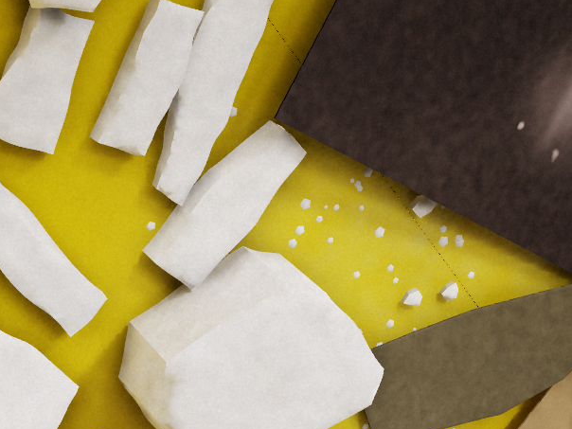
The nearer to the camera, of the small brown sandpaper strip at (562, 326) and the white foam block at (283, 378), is the white foam block.
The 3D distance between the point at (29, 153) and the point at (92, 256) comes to 23mm.
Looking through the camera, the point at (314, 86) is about 242mm away.
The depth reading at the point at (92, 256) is 242mm.
